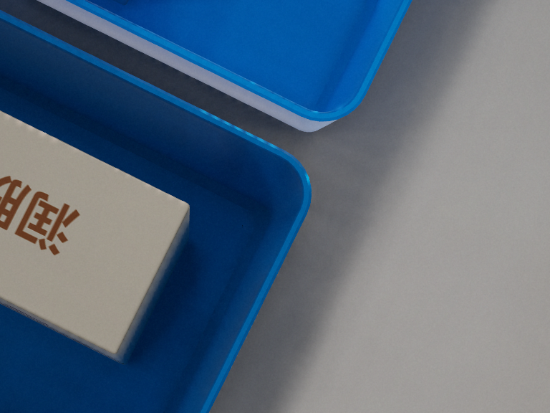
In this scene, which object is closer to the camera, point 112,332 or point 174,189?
point 112,332

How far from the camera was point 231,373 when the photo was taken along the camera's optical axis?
0.673 metres

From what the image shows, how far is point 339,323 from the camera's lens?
67.6 cm

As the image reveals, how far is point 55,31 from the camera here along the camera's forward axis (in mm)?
681

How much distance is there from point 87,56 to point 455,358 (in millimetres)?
145

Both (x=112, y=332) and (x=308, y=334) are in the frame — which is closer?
(x=112, y=332)

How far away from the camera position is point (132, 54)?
68.1 centimetres

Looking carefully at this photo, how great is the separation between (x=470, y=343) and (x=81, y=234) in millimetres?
147

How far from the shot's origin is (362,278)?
67.7cm

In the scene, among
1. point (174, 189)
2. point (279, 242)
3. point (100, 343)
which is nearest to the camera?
point (100, 343)

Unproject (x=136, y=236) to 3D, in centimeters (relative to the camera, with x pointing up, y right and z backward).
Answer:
(-0.7, -3.3, -57.5)

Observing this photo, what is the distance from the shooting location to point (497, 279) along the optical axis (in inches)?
26.72

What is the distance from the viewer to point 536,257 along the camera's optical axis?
2.230ft

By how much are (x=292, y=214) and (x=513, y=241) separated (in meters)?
0.092

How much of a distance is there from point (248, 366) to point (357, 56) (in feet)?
0.303

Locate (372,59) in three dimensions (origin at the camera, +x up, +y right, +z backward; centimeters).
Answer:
(3.7, 2.5, -60.9)

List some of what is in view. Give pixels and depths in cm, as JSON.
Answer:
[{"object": "cream box", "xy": [107, 267], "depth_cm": 57.4}]

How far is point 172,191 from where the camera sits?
2.212ft
